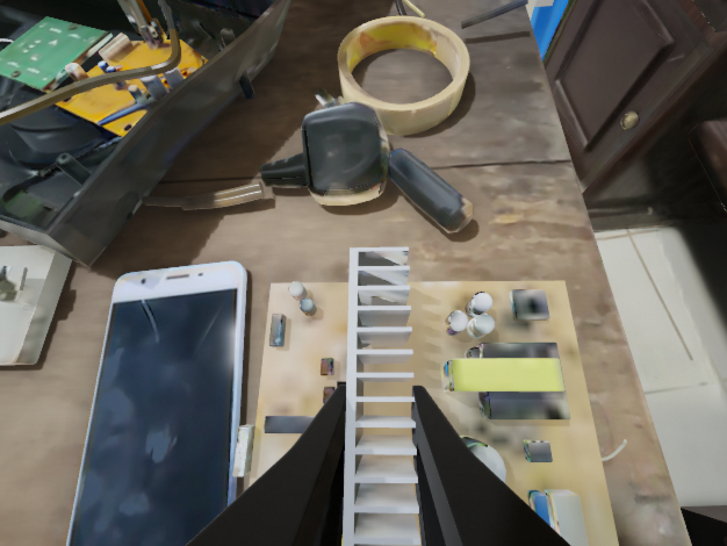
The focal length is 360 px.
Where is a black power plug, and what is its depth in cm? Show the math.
Pixel: (361, 151)
Endpoints: (315, 199), (345, 103)
Size in the image = √((345 - 315)² + (199 - 103)²) = 101 px
Actual size ≈ 6.0 cm
Distance from the camera = focal length · actual size / size in the image = 360 · 6.0 / 101 = 21.4 cm
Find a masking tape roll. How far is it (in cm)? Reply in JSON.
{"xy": [394, 37], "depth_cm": 26.0}
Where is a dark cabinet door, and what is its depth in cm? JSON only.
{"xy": [628, 50], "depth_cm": 52.1}
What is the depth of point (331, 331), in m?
0.139
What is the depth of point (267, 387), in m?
0.133
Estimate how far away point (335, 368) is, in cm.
13.4
